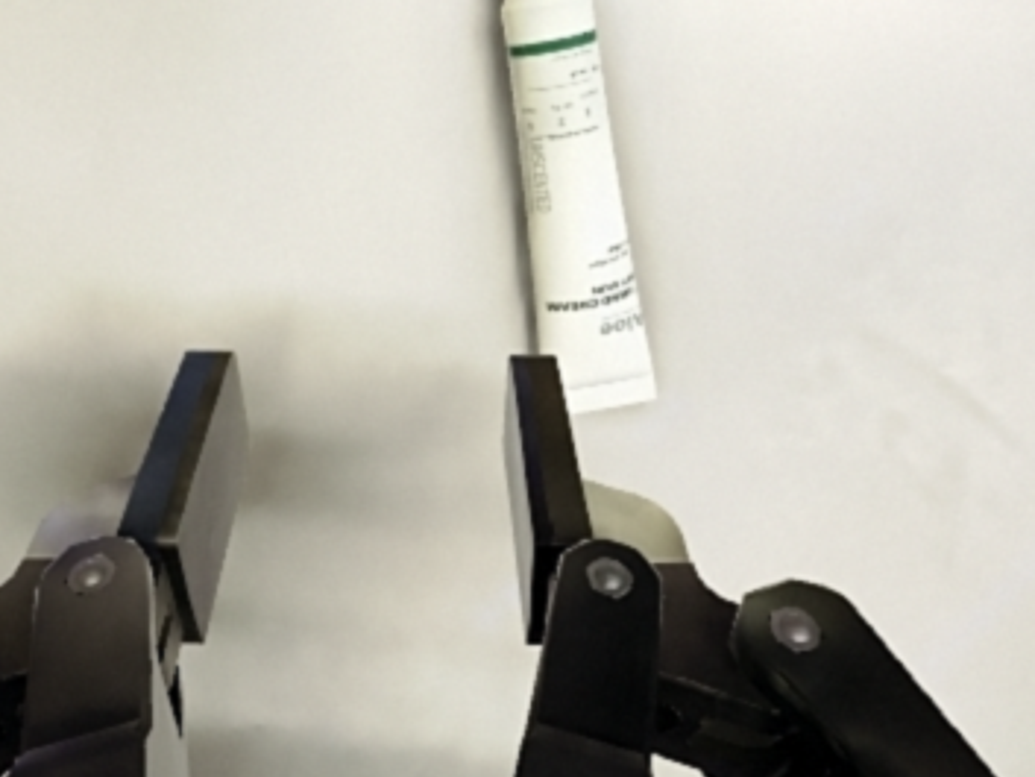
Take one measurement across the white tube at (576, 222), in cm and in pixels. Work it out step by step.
Real size ≈ 2.6 cm
Endpoints: (527, 231), (623, 215)
Size in the image = √((623 − 527)² + (231 − 215)²) = 97 px
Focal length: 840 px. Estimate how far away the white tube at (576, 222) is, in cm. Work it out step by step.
Distance = focal length × real size ÷ size in the image = 840 × 2.6 ÷ 97 = 22.5 cm
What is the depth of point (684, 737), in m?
0.09
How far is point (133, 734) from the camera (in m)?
0.07
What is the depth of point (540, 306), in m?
0.23
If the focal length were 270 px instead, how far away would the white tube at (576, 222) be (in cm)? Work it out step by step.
Distance = focal length × real size ÷ size in the image = 270 × 2.6 ÷ 97 = 7.2 cm
